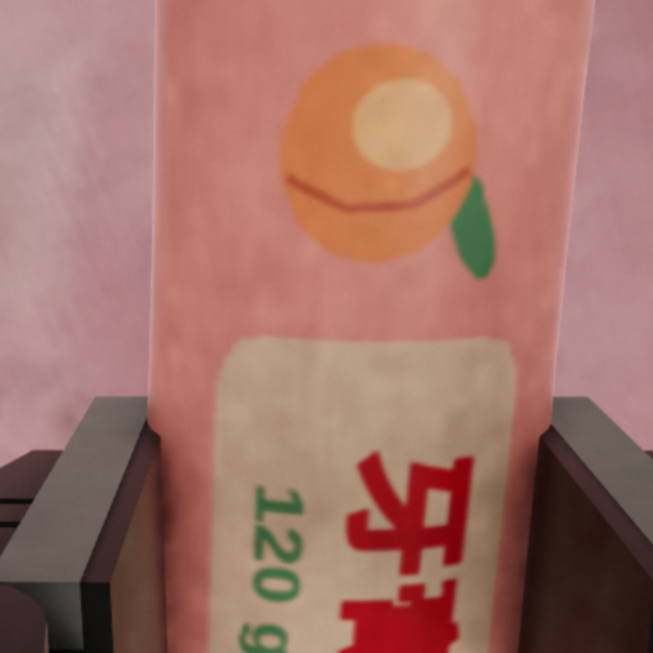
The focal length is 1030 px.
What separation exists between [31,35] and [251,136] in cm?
16.8

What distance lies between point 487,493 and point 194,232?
28 mm

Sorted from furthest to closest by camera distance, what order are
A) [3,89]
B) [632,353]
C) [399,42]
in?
[632,353]
[3,89]
[399,42]

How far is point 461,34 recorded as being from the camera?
0.060 meters

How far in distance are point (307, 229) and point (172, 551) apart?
29mm

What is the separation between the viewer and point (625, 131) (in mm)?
224

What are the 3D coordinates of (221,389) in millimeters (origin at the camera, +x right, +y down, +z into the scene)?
(-7, 4, 70)

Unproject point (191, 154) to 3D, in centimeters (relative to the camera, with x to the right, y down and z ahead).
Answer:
(-0.9, -1.1, 6.6)

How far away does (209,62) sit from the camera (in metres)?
0.063

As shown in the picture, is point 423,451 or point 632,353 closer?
point 423,451

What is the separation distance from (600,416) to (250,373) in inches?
1.18

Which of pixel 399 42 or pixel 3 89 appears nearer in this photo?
pixel 399 42

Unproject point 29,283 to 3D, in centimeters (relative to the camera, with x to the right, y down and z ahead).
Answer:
(-6.6, -0.9, 22.6)

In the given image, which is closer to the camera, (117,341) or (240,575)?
(240,575)

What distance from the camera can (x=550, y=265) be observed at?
7.1 cm

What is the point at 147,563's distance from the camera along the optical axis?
2.67 inches

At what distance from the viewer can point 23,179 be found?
0.220 metres

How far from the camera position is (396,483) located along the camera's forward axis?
7.2 cm

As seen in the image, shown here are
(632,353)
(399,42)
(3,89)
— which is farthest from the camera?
(632,353)

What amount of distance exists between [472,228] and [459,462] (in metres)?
0.017

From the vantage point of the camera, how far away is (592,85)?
0.727 ft

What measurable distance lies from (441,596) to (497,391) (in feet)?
0.055

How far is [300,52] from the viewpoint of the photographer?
0.197ft
